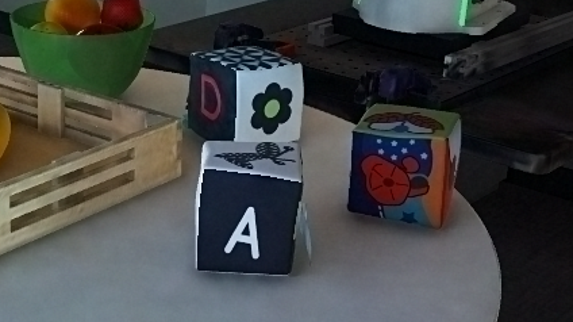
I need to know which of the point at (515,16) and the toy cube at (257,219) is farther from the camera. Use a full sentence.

Of the point at (515,16) and the toy cube at (257,219), the more remote from the camera is the point at (515,16).

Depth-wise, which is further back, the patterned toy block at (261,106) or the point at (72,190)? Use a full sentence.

Of the patterned toy block at (261,106) and the point at (72,190), the more remote from the camera is the patterned toy block at (261,106).

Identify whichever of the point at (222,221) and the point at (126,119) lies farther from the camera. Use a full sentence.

Of the point at (222,221) and the point at (126,119), the one farther from the camera is the point at (126,119).

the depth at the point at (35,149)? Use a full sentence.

In camera coordinates, the point at (35,149) has a depth of 115.3 centimeters.

